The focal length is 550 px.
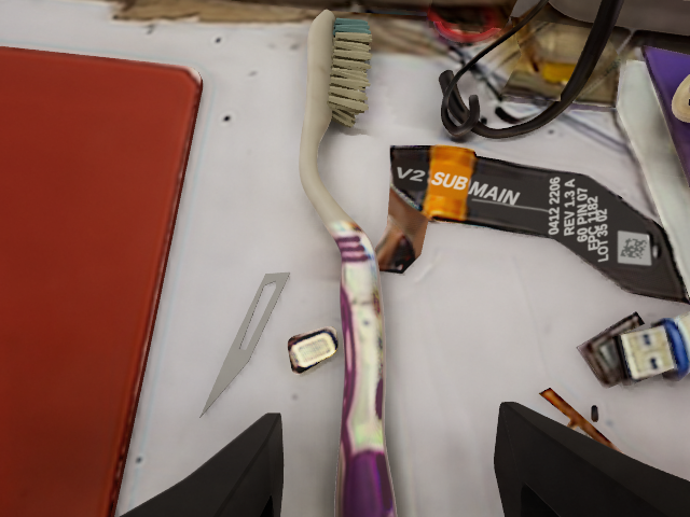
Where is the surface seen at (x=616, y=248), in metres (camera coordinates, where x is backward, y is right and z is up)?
(-0.146, 0.073, 0.003)

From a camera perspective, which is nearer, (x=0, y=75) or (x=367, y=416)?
(x=367, y=416)

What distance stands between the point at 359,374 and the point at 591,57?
0.350 feet

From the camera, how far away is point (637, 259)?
14.6 cm

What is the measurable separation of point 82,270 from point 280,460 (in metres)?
0.080

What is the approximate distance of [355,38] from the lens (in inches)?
5.91

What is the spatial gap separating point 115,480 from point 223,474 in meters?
0.078

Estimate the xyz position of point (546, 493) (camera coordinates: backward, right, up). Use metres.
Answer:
(-0.076, 0.028, -0.033)

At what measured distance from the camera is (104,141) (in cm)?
15.2

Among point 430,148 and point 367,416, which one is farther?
point 430,148

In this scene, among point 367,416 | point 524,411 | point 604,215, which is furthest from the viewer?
point 604,215

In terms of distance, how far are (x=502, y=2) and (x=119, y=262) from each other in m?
0.127

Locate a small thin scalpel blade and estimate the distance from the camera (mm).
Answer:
(242, 355), 138 mm

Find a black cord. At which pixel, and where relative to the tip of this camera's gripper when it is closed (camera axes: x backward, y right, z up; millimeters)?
[470, 121], offset (-51, 27, 71)

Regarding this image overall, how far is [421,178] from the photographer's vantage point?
15.1cm

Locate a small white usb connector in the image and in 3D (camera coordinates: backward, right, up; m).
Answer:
(651,360), at (-0.134, 0.075, -0.025)

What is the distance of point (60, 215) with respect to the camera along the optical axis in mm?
146

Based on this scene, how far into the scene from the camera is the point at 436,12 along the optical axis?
0.160 m

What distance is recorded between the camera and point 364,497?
0.388 ft

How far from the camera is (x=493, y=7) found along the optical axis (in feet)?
0.509
